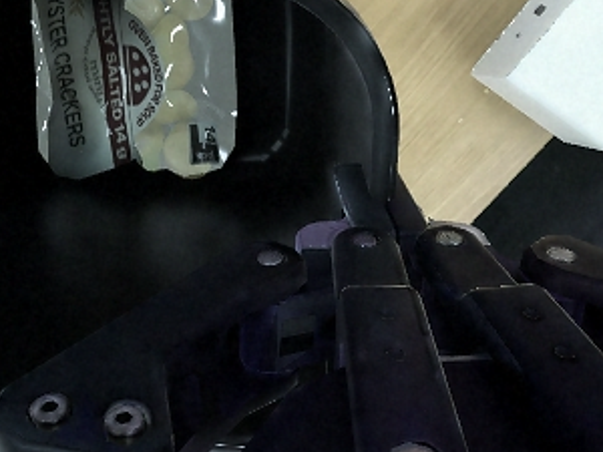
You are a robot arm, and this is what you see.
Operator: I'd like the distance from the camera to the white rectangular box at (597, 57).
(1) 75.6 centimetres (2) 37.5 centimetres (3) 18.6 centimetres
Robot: (2)
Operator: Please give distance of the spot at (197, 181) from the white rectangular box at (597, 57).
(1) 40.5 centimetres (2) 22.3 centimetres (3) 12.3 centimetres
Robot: (2)
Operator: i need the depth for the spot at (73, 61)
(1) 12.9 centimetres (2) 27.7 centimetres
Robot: (2)
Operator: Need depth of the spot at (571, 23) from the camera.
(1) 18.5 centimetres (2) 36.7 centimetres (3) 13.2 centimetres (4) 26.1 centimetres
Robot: (2)
